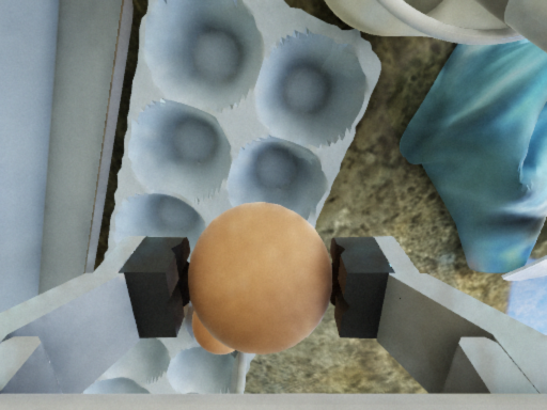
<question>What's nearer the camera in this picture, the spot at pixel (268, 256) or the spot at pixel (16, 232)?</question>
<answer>spot at pixel (268, 256)</answer>
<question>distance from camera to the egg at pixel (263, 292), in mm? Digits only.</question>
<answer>60</answer>
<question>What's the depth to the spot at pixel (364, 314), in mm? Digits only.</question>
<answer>66</answer>
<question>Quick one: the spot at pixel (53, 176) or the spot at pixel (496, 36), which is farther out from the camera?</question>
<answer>spot at pixel (53, 176)</answer>
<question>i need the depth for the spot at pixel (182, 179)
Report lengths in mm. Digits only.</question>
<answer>171</answer>
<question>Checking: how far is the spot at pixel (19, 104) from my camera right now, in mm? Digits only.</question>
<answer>137</answer>
